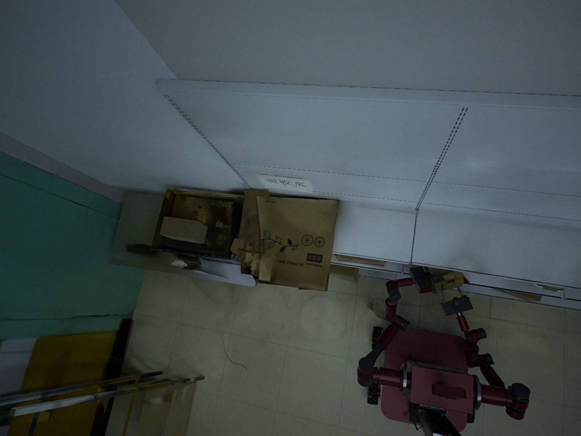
farther object (the parcel seen at <188, 231> | the white paper sign seen at <282, 182>): the parcel
pixel <413, 115>-pixel <309, 422> closer to camera: pixel <413, 115>
viewer distance to pixel <345, 111>: 1097 mm
